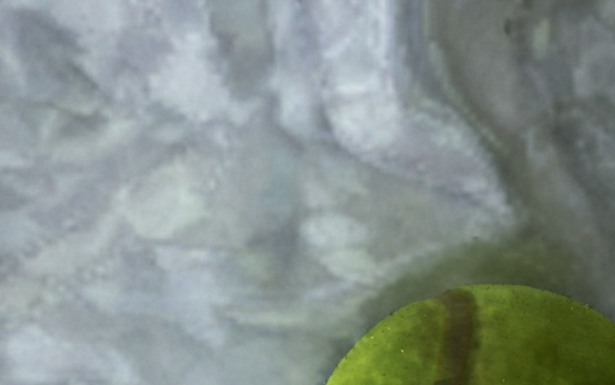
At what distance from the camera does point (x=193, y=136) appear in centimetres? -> 18.5 cm
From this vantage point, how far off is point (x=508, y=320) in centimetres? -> 15.8 cm
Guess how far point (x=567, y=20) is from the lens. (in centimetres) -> 18.3 cm
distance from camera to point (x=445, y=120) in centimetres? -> 17.2 cm
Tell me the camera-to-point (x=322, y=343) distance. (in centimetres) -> 19.4 cm
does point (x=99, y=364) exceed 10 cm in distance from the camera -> Yes
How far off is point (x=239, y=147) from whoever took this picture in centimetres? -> 18.2 cm
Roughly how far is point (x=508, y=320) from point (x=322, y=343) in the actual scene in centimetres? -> 4.6 cm
